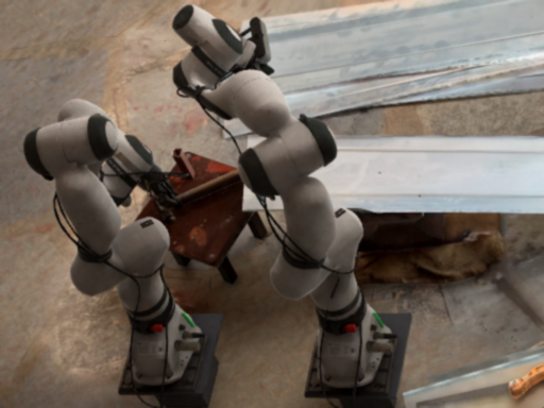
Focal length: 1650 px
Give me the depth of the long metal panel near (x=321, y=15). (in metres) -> 5.05 meters.
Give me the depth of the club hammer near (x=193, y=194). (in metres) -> 4.42 meters.
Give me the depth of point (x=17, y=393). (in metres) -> 4.49 meters.
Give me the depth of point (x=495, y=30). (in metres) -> 4.77 meters.
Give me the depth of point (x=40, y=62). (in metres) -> 5.32 meters.
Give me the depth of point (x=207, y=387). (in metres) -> 4.25 meters.
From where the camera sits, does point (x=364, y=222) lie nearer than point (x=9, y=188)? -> Yep
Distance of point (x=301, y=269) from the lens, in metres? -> 3.70 meters, roughly.
